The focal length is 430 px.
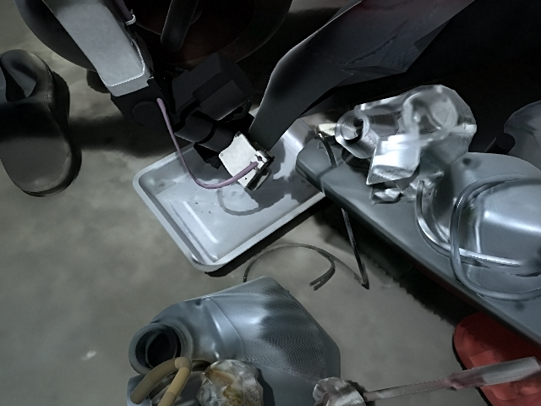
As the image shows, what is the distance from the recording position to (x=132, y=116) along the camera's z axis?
1.736 feet

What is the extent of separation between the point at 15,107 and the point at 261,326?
0.557 m

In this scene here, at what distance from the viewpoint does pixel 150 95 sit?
0.507m

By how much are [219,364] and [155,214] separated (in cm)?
30.5

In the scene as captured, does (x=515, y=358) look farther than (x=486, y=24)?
Yes

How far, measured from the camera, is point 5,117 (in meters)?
0.705

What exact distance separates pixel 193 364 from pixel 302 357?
0.126 meters

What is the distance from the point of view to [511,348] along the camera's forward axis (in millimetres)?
646

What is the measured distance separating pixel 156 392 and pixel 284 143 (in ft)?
1.677

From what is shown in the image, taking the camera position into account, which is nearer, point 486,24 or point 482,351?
point 486,24

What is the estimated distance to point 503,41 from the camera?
1.931 feet

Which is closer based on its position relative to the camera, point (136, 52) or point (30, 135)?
point (136, 52)

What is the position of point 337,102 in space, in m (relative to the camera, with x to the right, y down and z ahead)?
(0.093, -0.138, 0.590)

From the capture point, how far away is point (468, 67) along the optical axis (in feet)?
2.279

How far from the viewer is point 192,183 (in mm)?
757

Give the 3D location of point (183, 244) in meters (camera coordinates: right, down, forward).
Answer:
(-0.132, 0.062, 0.644)

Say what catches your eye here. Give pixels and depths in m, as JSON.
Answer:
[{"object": "thin grey cable", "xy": [357, 258], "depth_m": 0.577}, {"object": "silver hose", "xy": [435, 240], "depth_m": 0.397}, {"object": "tan hose", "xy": [183, 365], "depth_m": 0.377}]

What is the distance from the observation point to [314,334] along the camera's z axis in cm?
52.6
